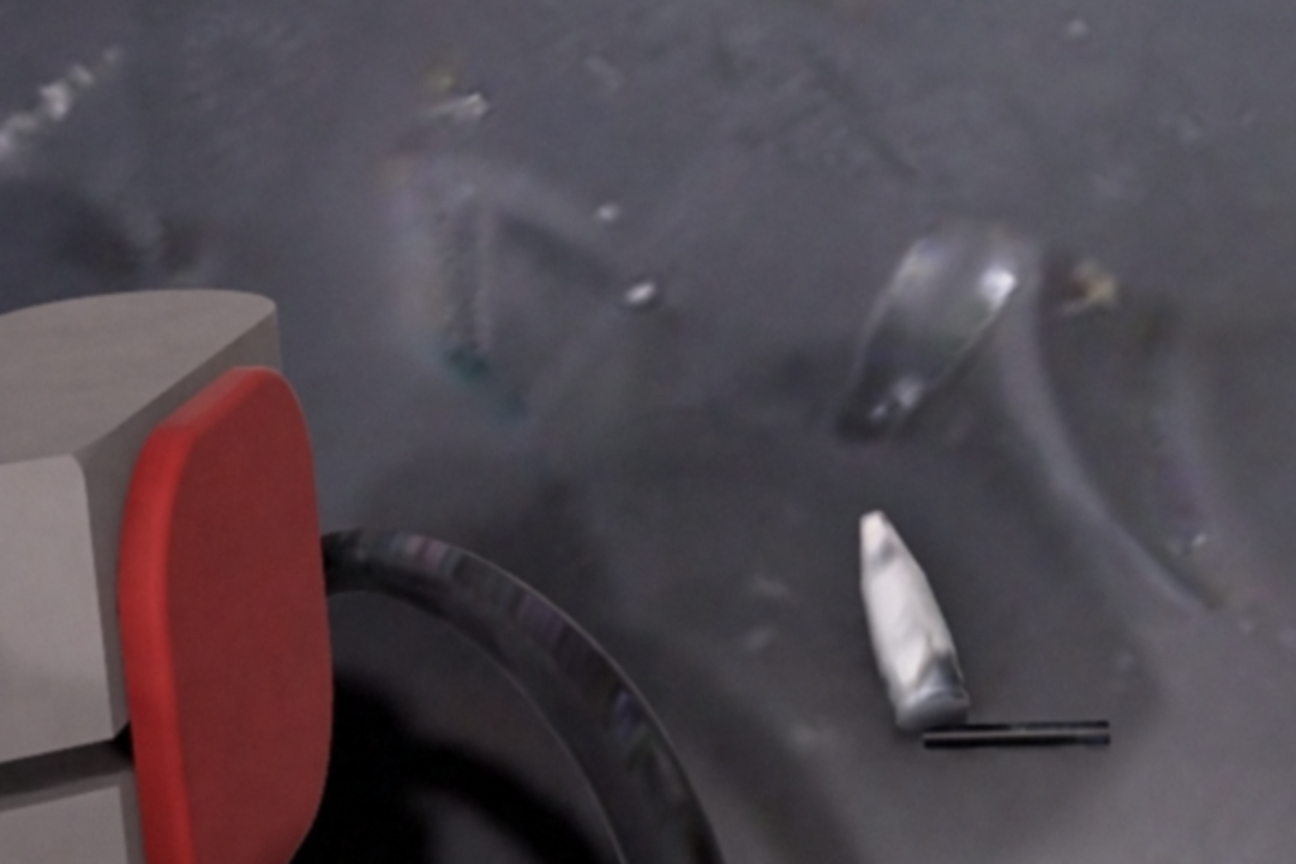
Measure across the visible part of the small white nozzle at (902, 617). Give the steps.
Physical span ≈ 2.1 cm
Opposite edges: (871, 513), (936, 726)
Span in the image = √((936 - 871)² + (726 - 513)²) = 223 px
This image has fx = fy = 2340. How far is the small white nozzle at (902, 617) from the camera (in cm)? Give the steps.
Distance from the camera = focal length · physical span / span in the image = 2340 · 2.1 / 223 = 22.0 cm
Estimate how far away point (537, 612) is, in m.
0.165
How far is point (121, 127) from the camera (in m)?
0.249
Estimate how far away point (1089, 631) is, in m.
0.218
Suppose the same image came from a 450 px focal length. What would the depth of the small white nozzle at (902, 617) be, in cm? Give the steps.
Distance from the camera = focal length · physical span / span in the image = 450 · 2.1 / 223 = 4.2 cm
